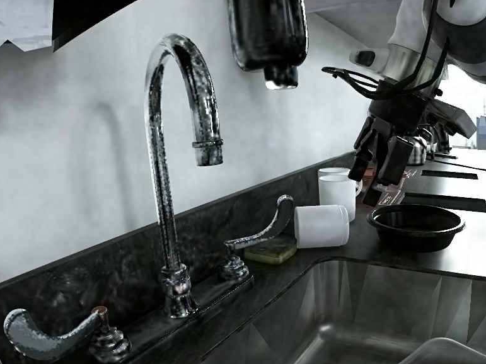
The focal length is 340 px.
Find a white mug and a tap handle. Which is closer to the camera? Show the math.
White mug: pixel (319, 232), depth ≈ 53.8 cm
Tap handle: pixel (29, 337), depth ≈ 21.8 cm
Comparison: 21.8 < 53.8
Closer to the camera: tap handle
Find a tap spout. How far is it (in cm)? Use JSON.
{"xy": [156, 67], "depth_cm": 28.1}
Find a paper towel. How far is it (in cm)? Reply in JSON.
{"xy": [20, 14], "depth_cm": 15.8}
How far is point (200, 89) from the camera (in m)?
0.205
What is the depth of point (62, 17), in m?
0.238
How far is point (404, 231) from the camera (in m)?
0.481
